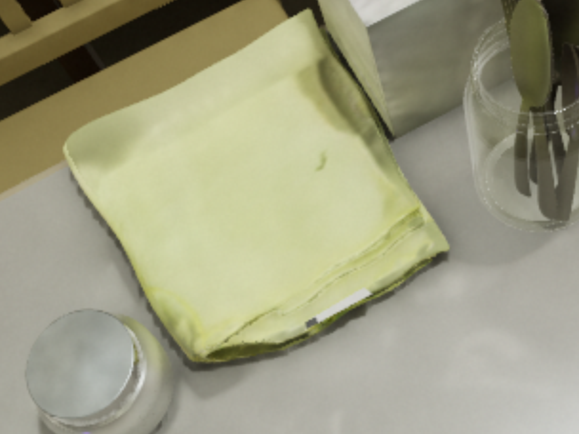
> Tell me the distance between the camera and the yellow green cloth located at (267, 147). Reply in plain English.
The distance between the lens and the yellow green cloth located at (267, 147) is 683 millimetres.
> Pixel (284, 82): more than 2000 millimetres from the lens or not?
no
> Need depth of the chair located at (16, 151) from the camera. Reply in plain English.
The camera is separated from the chair located at (16, 151) by 1144 millimetres.
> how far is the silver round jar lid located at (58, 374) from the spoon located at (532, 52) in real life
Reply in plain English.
The 3D distance between the spoon located at (532, 52) and the silver round jar lid located at (58, 374) comes to 323 millimetres.
